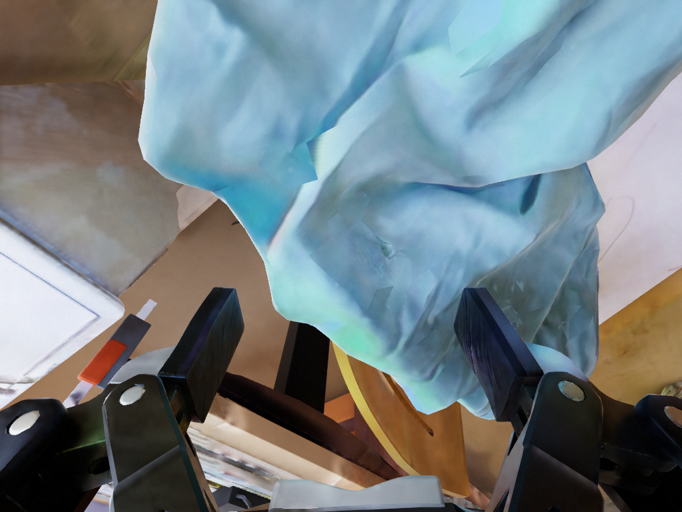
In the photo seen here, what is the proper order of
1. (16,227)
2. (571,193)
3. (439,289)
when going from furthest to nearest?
1. (16,227)
2. (571,193)
3. (439,289)

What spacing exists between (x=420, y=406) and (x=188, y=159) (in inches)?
5.26

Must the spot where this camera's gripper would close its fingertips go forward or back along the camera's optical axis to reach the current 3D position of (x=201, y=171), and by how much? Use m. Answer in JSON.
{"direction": "back", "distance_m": 0.037}

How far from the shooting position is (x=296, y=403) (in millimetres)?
549

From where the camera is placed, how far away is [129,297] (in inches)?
50.47

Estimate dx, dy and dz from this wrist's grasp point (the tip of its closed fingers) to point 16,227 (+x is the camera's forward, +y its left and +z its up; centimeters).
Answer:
(23.0, 38.6, 4.6)

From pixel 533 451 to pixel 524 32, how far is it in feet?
0.321

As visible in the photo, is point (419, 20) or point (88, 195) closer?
point (419, 20)

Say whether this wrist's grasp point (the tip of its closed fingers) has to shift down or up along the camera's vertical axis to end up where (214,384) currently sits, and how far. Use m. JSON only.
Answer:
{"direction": "down", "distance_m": 0.027}

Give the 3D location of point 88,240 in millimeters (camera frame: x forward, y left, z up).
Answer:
(417, 353, 22)

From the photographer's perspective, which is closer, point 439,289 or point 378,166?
point 378,166

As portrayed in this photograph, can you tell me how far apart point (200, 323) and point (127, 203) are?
0.531 m

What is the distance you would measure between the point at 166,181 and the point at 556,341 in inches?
26.66

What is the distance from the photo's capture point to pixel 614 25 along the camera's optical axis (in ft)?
0.293

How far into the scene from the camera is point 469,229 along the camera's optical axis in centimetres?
12.2

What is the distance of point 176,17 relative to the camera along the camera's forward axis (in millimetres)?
79

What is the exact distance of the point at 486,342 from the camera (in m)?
0.089

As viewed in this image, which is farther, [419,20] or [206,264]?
[206,264]

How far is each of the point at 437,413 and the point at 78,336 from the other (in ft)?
1.733

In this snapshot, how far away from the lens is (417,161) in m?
0.100

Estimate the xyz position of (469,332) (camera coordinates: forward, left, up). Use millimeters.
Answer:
(100, -43, -26)

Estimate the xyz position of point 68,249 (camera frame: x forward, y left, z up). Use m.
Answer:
(0.388, 0.356, 0.008)

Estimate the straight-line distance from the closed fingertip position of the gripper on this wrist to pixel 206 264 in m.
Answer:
1.194

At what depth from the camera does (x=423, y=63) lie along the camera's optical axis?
96 mm

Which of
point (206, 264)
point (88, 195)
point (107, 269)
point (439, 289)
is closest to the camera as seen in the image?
point (439, 289)

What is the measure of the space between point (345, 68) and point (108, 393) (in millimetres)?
108

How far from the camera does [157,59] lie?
0.084 meters
